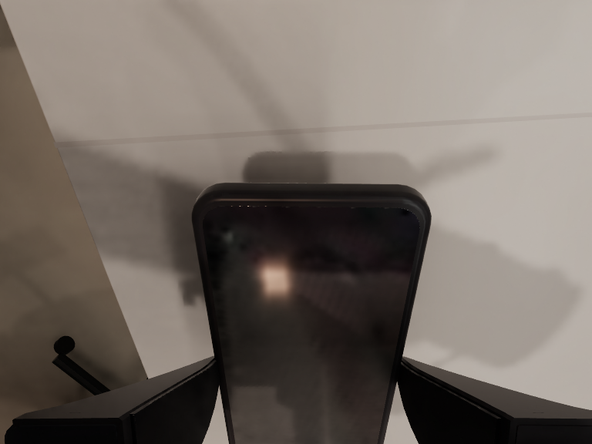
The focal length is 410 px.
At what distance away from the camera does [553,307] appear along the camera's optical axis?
0.729 feet

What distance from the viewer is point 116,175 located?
188mm

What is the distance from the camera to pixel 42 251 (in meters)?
1.154

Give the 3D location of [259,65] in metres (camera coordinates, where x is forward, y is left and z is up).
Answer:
(0.161, 0.015, 0.062)

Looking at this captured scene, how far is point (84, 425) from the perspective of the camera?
0.310ft

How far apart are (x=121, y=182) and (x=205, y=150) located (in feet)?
0.146

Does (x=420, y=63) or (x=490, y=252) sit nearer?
(x=420, y=63)

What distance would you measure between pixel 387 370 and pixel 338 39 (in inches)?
5.18

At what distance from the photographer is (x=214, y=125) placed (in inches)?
6.86

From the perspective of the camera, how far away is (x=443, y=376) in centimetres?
13.6

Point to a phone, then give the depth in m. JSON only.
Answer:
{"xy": [301, 279], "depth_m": 0.138}

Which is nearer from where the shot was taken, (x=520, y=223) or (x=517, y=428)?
(x=517, y=428)

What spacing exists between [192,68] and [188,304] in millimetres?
128

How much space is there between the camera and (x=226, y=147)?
0.179 m

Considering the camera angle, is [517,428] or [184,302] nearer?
[517,428]

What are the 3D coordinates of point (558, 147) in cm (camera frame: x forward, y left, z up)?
(17.5, -11.3, 3.2)

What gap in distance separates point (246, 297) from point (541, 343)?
191mm

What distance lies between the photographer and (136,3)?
151mm
